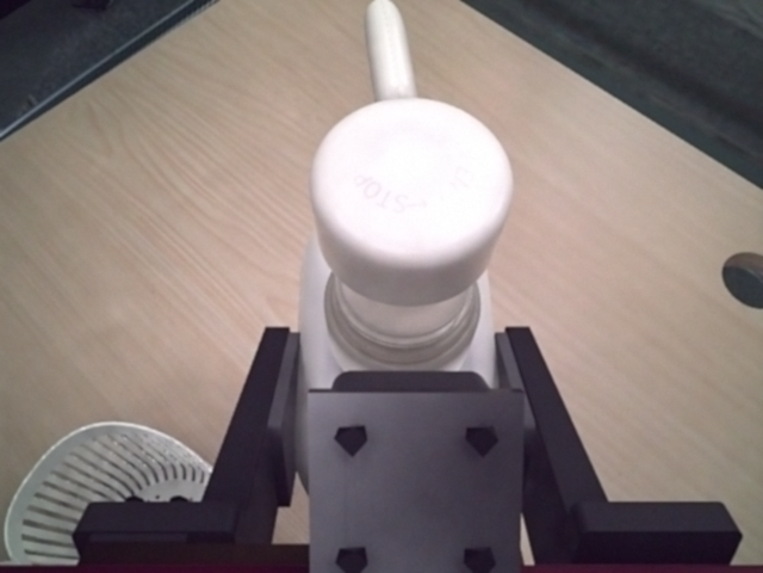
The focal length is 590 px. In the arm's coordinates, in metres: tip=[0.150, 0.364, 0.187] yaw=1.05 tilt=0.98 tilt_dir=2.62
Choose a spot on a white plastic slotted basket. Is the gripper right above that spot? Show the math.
White plastic slotted basket: at (172, 486)
Where the gripper would land: (386, 488)
Error right in the picture ≈ -0.143 m
Error up in the picture ≈ 0.000 m
Picture right, in the arm's axes = (cos(yaw), sin(yaw)) = (cos(1.05), sin(1.05)) = (0.498, 0.867)
Picture up, in the arm's axes = (-sin(yaw), cos(yaw)) = (-0.867, 0.498)
Move = error right × picture right + error up × picture up = -0.143 × (0.498, 0.867) + 0.000 × (-0.867, 0.498) = (-0.071, -0.124) m
New position = tip + move = (0.150, 0.364) + (-0.071, -0.124) = (0.079, 0.240) m
Distance to move = √((-0.071)² + (-0.124)²) = 0.143 m
Lined up (within 0.02 m)? 0.143 ≥ 0.02, so no
